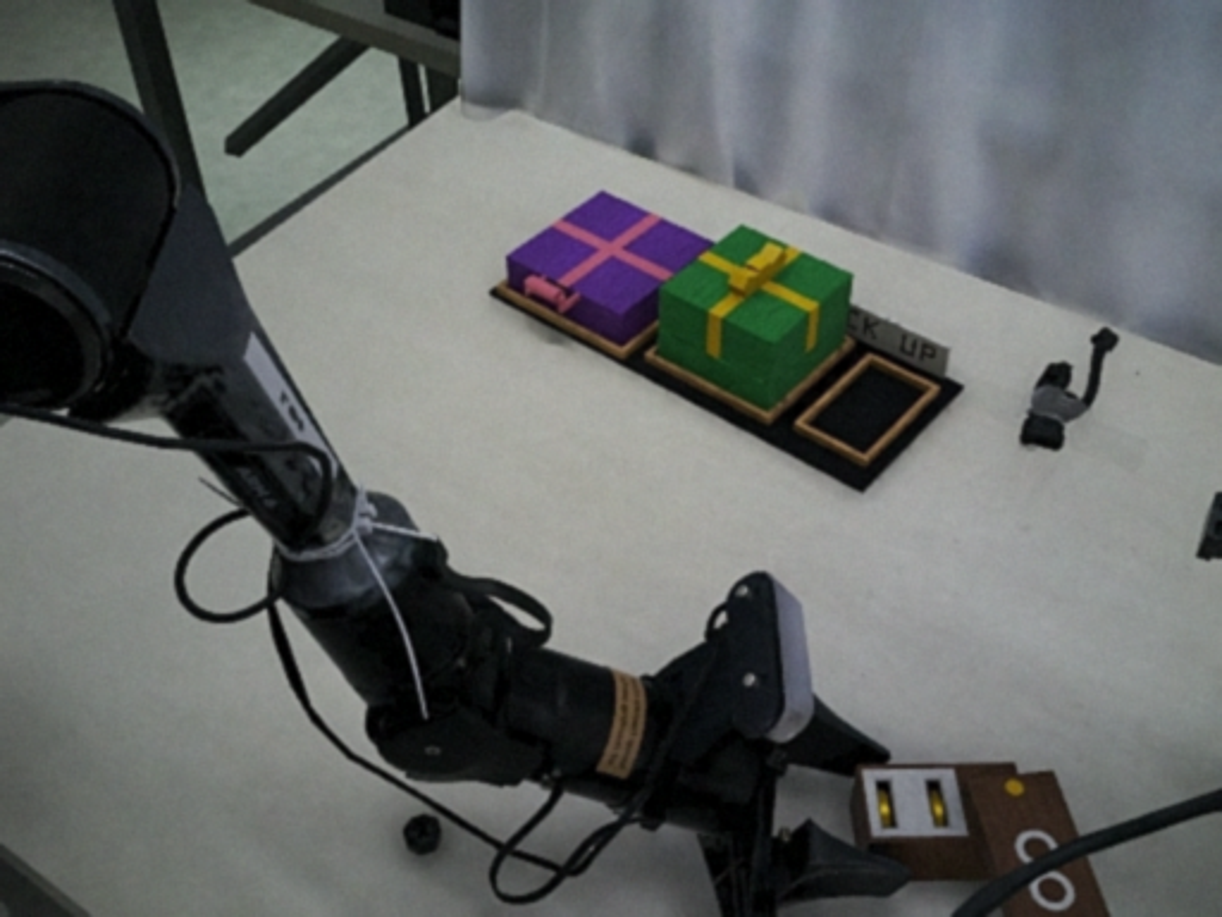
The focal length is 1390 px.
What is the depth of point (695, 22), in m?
1.020
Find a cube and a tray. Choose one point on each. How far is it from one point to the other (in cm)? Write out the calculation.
Cube: pixel (750, 271), depth ≈ 87.7 cm
Tray: pixel (831, 402), depth ≈ 89.9 cm
Offset in the image plane ≈ 9.8 cm
Depth offset = 89.9 - 87.7 = 2.2 cm
Straight-line distance = √(offset in the image plane² + depth offset²) = √(9.8² + 2.2²) = 10.0 cm
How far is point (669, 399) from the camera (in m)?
0.911
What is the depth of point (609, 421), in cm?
89.7
